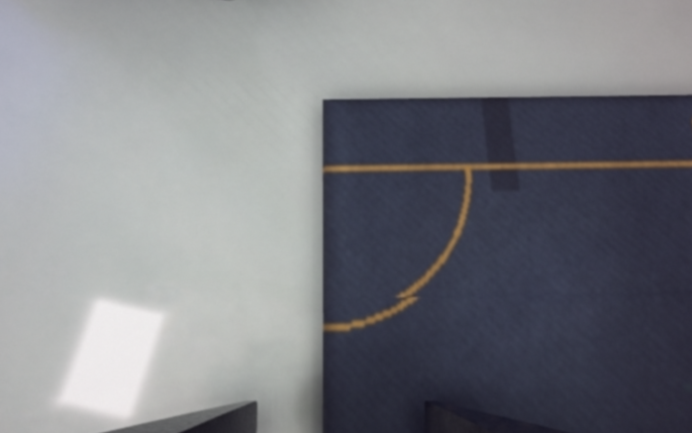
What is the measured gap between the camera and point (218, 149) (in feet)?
0.475

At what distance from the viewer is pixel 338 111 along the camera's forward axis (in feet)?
0.468

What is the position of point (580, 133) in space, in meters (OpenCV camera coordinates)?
(0.091, -0.032, 0.140)

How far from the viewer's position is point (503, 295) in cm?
12.6

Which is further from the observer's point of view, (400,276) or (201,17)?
(201,17)

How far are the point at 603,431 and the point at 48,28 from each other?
263 mm

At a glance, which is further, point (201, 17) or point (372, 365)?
point (201, 17)

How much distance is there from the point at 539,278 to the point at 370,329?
6.2cm

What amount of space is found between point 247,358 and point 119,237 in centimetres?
6.6

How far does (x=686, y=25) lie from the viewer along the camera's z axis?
0.158 meters

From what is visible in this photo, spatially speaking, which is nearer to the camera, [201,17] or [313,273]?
[313,273]

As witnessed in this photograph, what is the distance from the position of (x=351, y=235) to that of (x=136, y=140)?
0.095 metres

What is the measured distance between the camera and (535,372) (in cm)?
12.0

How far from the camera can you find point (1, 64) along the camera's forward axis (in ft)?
0.506

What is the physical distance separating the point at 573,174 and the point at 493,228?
38 mm

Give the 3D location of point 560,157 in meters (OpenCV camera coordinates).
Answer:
(0.082, -0.023, 0.138)

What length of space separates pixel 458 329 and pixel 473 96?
0.306ft

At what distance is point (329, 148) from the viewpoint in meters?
0.139

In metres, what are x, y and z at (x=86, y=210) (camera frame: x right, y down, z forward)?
(-0.099, -0.002, 0.139)

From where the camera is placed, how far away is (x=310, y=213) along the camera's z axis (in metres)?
0.138

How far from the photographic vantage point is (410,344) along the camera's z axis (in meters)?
0.122
